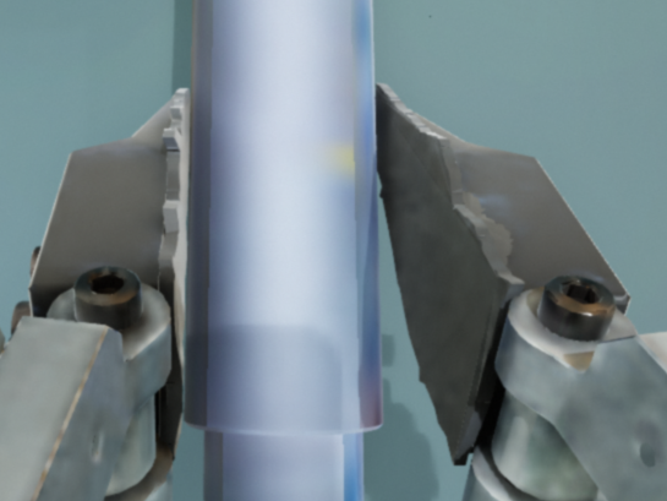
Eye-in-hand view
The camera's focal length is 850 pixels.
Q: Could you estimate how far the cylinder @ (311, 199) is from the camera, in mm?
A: 109
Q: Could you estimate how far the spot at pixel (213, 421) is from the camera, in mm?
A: 107
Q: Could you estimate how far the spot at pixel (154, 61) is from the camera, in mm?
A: 153
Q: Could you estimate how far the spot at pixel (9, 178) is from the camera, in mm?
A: 147
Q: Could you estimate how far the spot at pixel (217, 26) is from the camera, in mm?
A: 113
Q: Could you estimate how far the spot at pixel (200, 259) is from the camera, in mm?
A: 112
